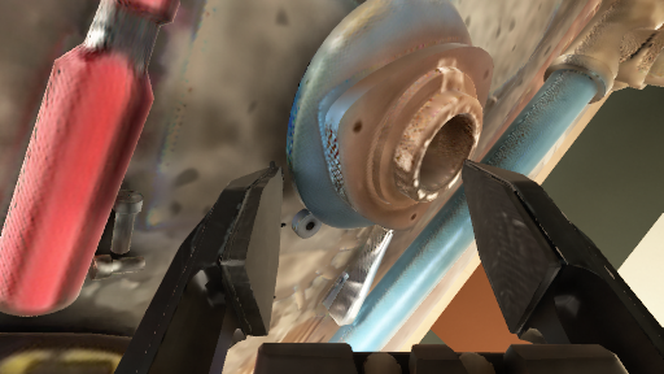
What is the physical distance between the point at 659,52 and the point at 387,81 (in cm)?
18.4

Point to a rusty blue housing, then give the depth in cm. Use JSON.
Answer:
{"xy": [379, 101], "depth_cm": 10.0}

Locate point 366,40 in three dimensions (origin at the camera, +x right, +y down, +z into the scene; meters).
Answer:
(0.011, -0.045, 0.098)

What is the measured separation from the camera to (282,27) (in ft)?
0.332

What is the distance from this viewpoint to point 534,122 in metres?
0.190

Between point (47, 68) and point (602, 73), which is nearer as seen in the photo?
point (47, 68)

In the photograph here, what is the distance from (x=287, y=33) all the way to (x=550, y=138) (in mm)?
170

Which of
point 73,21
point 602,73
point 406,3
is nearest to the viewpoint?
point 73,21

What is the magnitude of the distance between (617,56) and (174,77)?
238 millimetres

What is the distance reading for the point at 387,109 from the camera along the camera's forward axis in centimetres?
10.3

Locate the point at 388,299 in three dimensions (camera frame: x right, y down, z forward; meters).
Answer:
(0.034, 0.068, 0.191)

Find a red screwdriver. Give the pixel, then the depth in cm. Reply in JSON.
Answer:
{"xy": [40, 252], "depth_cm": 7.3}

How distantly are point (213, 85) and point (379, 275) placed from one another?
0.183 meters

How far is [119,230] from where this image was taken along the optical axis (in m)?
0.095

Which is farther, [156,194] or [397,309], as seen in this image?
[397,309]

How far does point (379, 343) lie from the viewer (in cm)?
19.2

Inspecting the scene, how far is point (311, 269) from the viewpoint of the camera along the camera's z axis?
0.580 feet

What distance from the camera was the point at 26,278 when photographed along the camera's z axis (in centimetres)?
7.4

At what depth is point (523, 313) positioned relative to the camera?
69 millimetres
